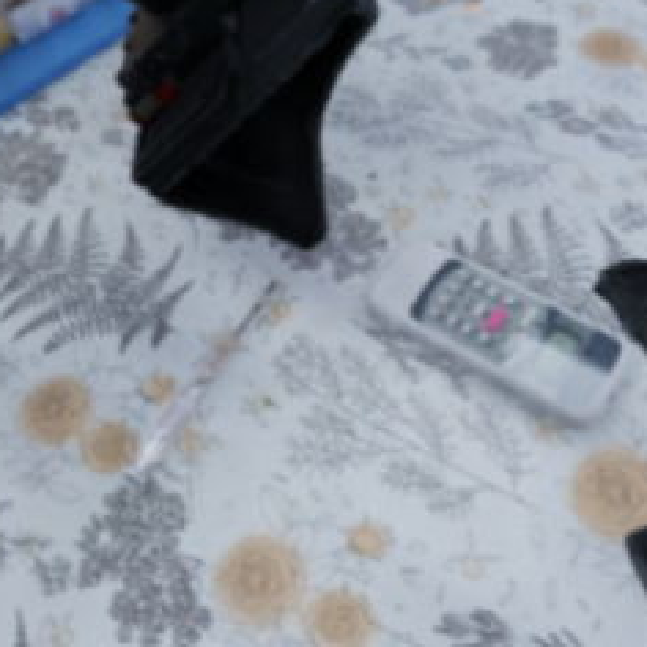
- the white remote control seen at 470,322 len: 5 inches
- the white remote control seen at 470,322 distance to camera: 17 inches
